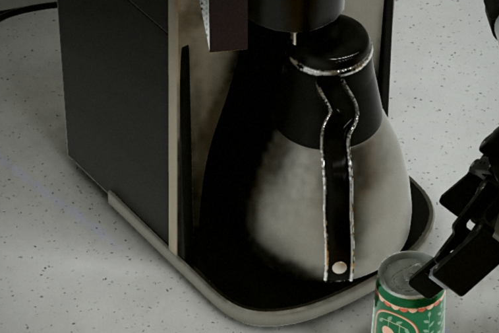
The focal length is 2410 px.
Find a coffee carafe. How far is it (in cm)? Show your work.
Pixel: (324, 138)
Endpoints: (244, 166), (407, 170)
Size in pixels = √((407 − 244)² + (170 − 166)²) = 163 px
Actual size ≈ 12.8 cm
Depth = focal length × actual size ÷ size in pixels = 2410 × 12.8 ÷ 163 = 189.3 cm
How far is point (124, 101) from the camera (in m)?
1.901
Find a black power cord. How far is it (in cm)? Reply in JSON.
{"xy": [24, 10], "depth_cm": 208.1}
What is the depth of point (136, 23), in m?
1.827
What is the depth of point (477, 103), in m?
2.105
